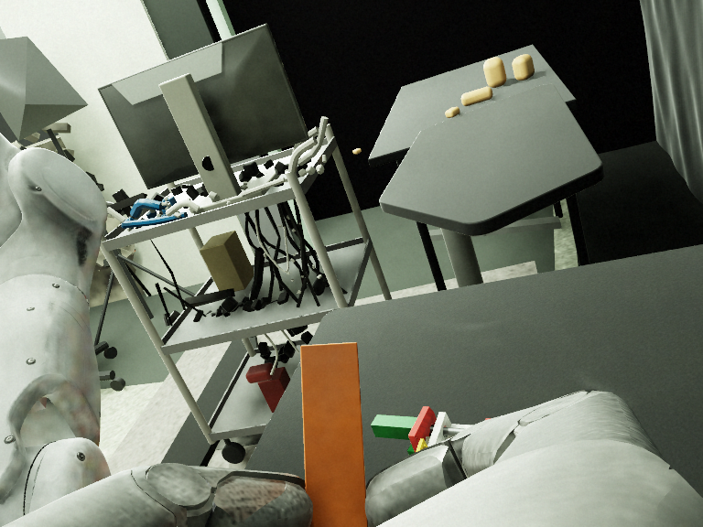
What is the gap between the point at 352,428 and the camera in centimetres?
12.1

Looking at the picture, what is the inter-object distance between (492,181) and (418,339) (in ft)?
1.480

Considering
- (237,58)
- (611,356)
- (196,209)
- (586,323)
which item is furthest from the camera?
(196,209)

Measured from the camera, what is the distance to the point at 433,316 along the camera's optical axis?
32.63 inches

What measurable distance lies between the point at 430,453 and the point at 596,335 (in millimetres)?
616

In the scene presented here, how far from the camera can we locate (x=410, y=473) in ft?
0.375

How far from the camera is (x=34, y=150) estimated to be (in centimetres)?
59.0

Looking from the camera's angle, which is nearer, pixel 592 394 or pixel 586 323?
pixel 592 394

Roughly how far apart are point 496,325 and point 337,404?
0.664 m

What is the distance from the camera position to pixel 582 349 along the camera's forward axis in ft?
2.167

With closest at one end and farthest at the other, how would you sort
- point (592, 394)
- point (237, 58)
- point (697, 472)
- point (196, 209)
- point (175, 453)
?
point (592, 394) < point (697, 472) < point (237, 58) < point (196, 209) < point (175, 453)

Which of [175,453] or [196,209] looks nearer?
[196,209]

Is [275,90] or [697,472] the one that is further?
[275,90]

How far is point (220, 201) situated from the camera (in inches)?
54.33

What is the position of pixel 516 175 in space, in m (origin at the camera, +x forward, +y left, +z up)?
(1.105, -0.305, 0.163)

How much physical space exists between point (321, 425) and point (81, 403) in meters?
0.380

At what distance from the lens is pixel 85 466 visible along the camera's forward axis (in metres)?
0.379

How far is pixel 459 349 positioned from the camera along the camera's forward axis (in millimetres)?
737

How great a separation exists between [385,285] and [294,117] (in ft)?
2.239

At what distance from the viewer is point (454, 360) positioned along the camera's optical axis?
72.2 cm

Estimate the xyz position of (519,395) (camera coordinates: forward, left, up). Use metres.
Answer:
(0.628, -0.176, -0.139)

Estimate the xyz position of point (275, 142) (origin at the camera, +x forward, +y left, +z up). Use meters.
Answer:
(1.362, 0.172, 0.276)
